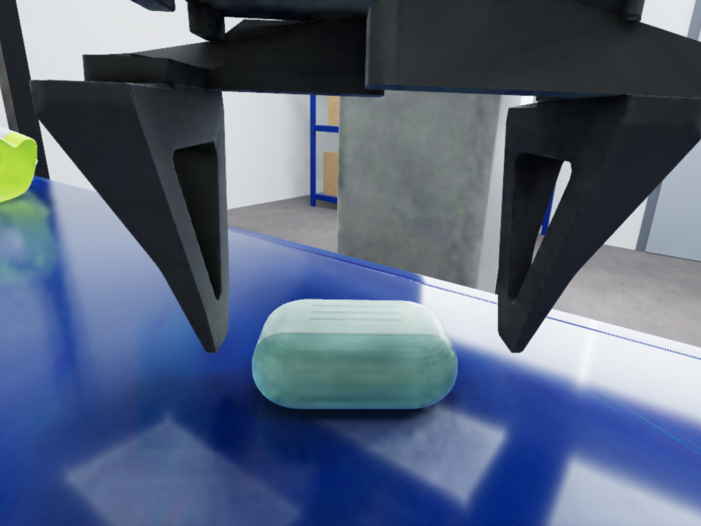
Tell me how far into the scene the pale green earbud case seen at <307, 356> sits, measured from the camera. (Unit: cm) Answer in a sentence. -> The pale green earbud case seen at <307, 356> sits about 12.0 cm away.
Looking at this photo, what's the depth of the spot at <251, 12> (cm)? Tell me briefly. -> Roughly 13.1 cm from the viewpoint.
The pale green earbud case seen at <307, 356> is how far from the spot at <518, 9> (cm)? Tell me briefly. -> Roughly 9.3 cm.
